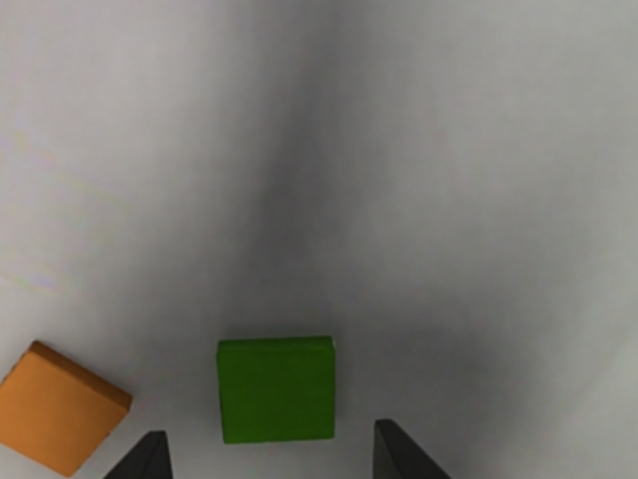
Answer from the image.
- How far is the surface at <272, 434> from me, looking through this camera in mm? Just the number.
= 136
- Distance of the surface at <273, 387> from camera < 300mm?
= Yes.
- Tell me if the surface at <30, 419> is nearer to the camera than 90mm.
= No.
- Distance of the surface at <274, 425> from the lens in mm? Just the number.
= 135
- What distance is there between the surface at <272, 434> and the surface at <273, 387> in mm? Just the number.
= 13
- What's the distance to the surface at <258, 439> from the camera position in mm? Just the number.
= 136
- Please report the distance between the lens and the surface at <246, 366>. Answer in mm. Just the number.
= 128
